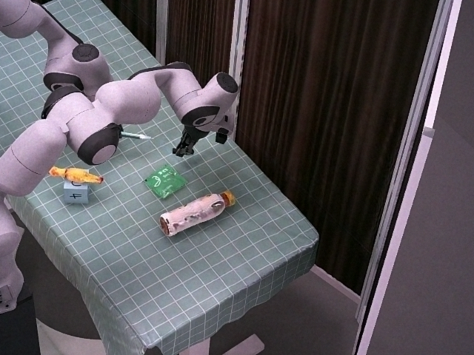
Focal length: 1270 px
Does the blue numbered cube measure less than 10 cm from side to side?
yes
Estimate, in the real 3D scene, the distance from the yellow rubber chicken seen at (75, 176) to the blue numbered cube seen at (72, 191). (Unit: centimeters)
5 cm
